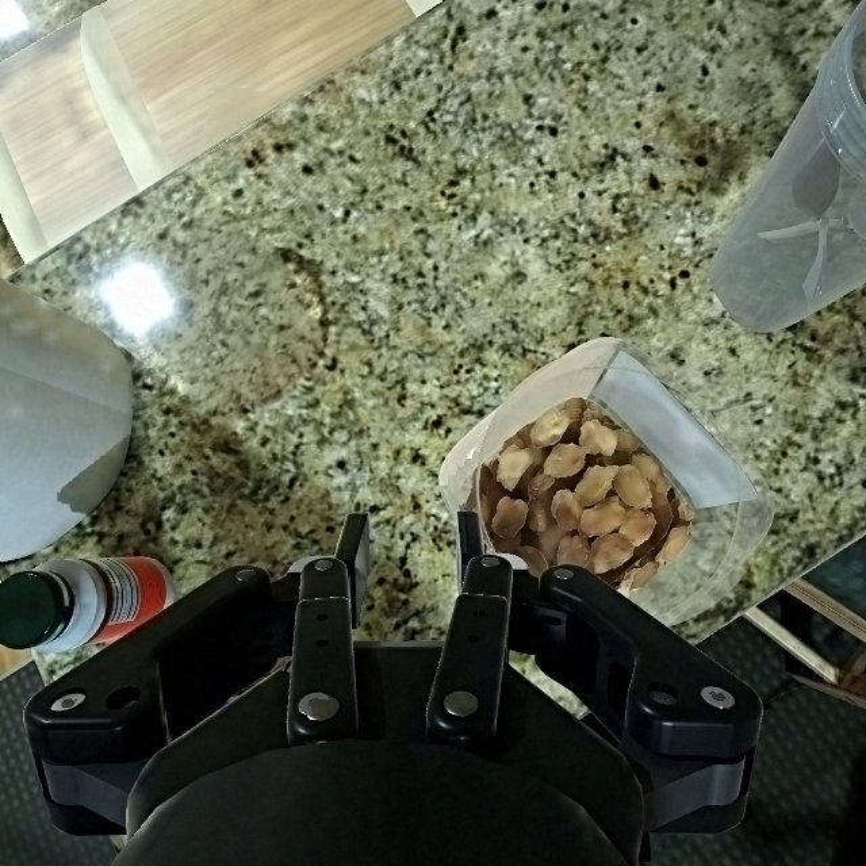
Compared with the fingertips, the walnut @ (571, 460) sits off to the side by 0.09m to the right.
Aligning the claw with the point at (219, 371) in the tool frame takes 0.15m to the left and 0.01m up.
To line the gripper up with the point at (784, 464), it needs to move 0.23m to the right.
In the left-right direction, the point at (537, 452) is displaced from the claw by 0.07m to the right.
